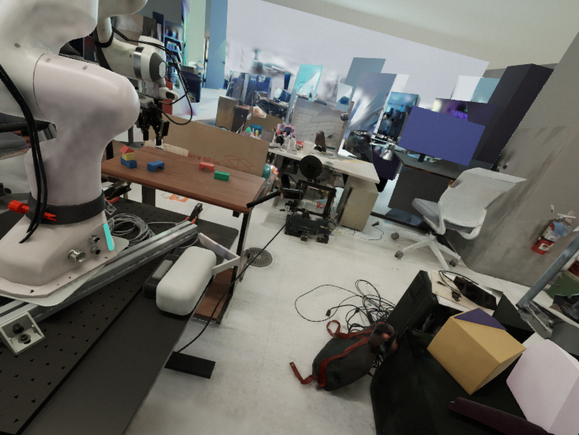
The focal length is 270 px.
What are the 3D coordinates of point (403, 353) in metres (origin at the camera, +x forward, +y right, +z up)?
(1.076, 0.462, -0.547)

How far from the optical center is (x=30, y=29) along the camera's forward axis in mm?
398

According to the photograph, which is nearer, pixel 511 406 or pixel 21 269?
pixel 21 269

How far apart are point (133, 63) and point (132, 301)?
0.700m

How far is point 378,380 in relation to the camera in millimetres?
1214

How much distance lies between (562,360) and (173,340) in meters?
1.150

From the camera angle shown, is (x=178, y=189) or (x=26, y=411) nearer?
(x=26, y=411)

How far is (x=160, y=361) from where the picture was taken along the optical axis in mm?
490

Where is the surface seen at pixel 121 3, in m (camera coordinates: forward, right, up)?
(0.637, -0.403, 0.511)

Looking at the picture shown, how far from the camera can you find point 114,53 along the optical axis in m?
0.788

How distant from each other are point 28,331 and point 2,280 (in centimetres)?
10.7

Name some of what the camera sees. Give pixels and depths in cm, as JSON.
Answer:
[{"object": "tan block", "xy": [481, 339], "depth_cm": 90.1}, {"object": "white rounded box", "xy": [185, 282], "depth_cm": 56.0}, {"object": "black disc", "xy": [313, 163], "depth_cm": 206.8}, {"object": "grey rucksack", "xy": [338, 368], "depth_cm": 114.3}]

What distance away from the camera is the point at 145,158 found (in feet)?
3.749

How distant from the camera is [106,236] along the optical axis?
23.01 inches

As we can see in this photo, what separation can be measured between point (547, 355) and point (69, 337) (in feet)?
4.387

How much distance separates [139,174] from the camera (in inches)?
39.73

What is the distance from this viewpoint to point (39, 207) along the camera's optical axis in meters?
0.477

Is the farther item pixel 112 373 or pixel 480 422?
pixel 480 422
